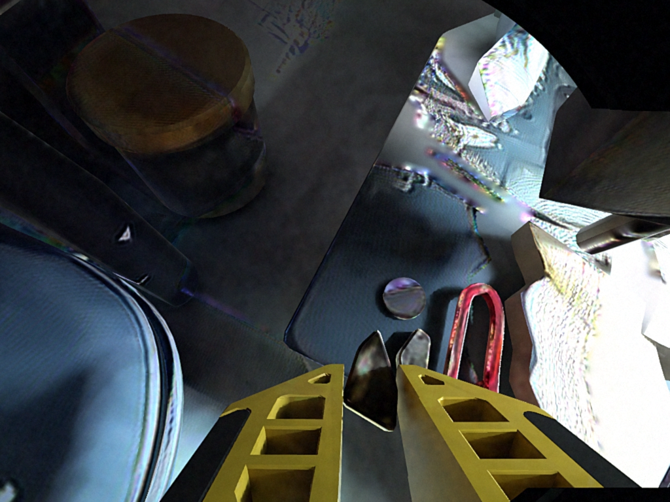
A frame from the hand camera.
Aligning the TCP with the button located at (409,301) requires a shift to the right.
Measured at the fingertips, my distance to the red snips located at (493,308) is 8.1 cm.
